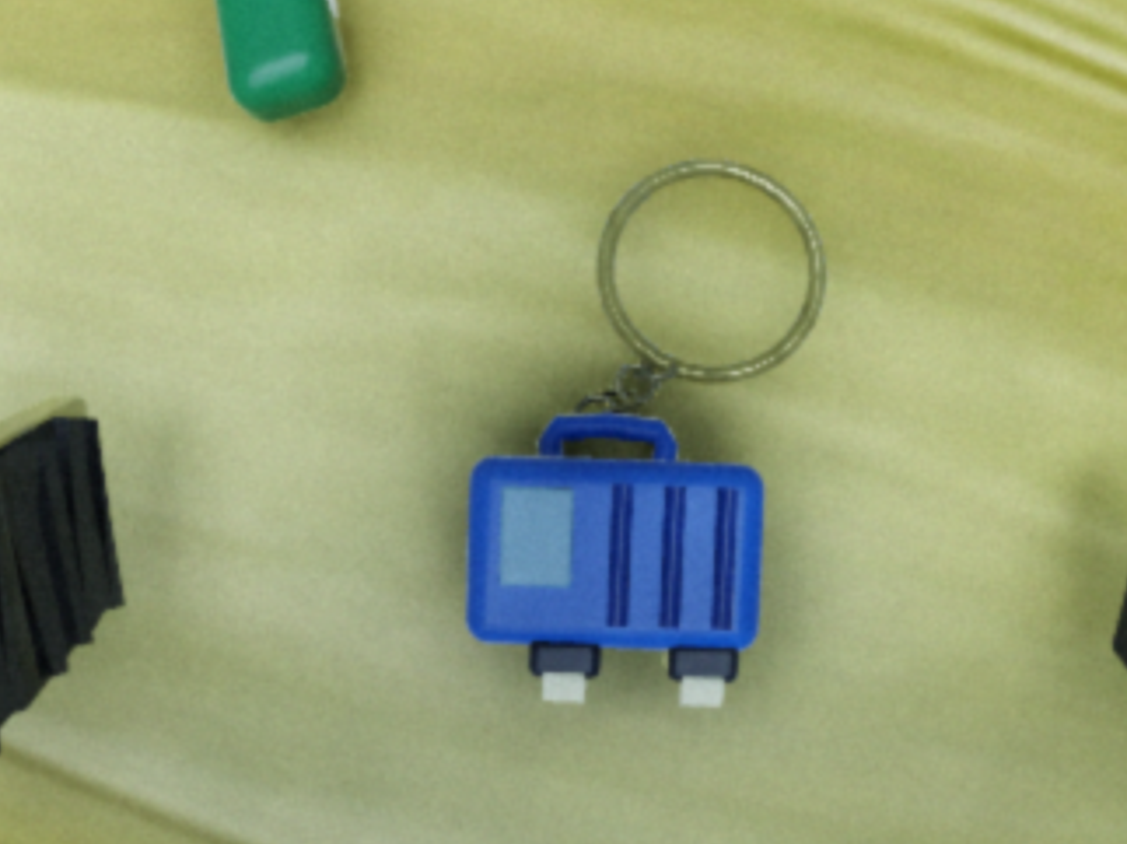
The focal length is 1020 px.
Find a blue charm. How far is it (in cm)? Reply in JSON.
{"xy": [526, 555], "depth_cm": 9.6}
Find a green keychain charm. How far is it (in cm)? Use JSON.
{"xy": [295, 61], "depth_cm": 9.7}
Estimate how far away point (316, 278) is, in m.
0.107
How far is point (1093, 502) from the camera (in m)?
0.105
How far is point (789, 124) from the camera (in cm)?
10.7
